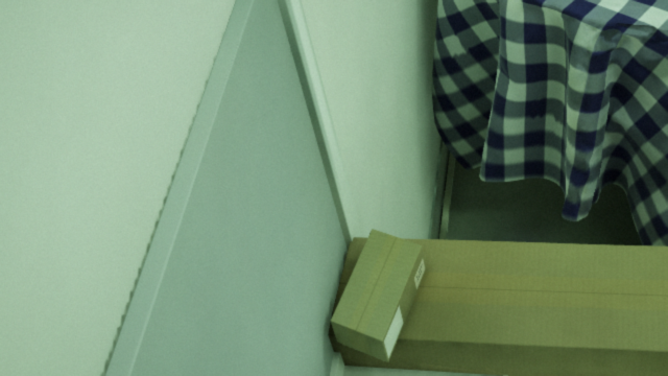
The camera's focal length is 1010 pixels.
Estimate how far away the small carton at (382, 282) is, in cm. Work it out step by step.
Actual size ≈ 15.9 cm
Opposite edges: (356, 349), (401, 238)
Apparent size = sqrt((401 - 356)^2 + (349 - 238)^2) = 120 px
Depth = focal length * actual size / apparent size = 1010 * 15.9 / 120 = 133.8 cm
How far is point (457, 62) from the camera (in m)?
2.163
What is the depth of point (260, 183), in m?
1.030
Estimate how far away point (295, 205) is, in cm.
115.9
